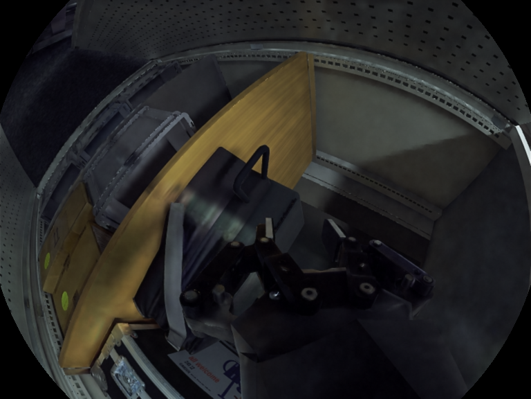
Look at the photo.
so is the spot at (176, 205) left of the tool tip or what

yes

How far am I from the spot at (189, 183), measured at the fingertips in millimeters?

292mm

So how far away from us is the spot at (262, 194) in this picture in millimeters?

443mm

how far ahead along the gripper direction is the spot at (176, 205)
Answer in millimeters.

177mm

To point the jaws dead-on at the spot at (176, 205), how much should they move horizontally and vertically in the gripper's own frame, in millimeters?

left: 202mm, down: 42mm

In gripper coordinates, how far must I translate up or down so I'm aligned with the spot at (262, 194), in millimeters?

down: 49mm

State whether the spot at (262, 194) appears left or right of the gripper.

left

